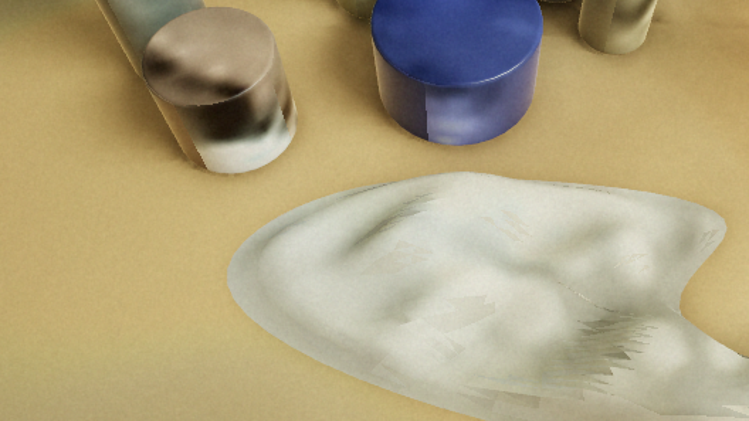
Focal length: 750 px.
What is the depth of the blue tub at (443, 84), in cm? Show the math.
Physical size ≈ 9.4 cm
Edges: (373, 52), (540, 52)
Size in pixels = 540 - 373 = 167 px
Distance from the camera = focal length × physical size / size in pixels = 750 × 9.4 / 167 = 42.2 cm
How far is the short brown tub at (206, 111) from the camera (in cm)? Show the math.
Physical size ≈ 9.5 cm
Edges: (186, 12), (262, 165)
Size in pixels = √((262 - 186)² + (165 - 12)²) = 171 px
Distance from the camera = focal length × physical size / size in pixels = 750 × 9.5 / 171 = 41.7 cm
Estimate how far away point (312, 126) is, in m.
0.461
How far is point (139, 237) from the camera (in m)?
0.419
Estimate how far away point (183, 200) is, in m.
0.432
